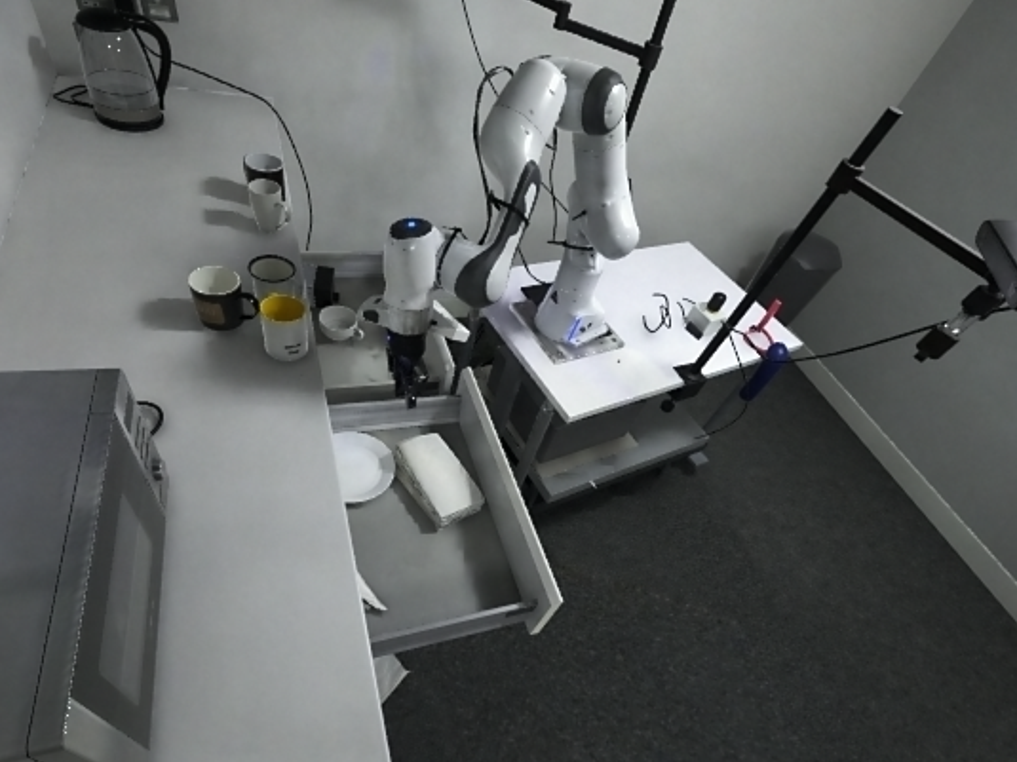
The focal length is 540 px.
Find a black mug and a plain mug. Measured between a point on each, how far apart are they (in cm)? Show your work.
Black mug: at (215, 310), depth ≈ 103.9 cm
Plain mug: at (268, 190), depth ≈ 128.1 cm
Gap across the image ≈ 35.3 cm
Depth gap = 128.1 - 103.9 = 24.2 cm
Straight-line distance = sqrt(gap across the image^2 + depth gap^2) = sqrt(35.3^2 + 24.2^2) = 42.8 cm
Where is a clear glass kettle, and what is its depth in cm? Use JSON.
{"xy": [101, 52], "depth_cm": 131.4}
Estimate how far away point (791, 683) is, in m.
1.88
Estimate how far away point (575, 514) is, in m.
2.12
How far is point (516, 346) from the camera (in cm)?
148.1
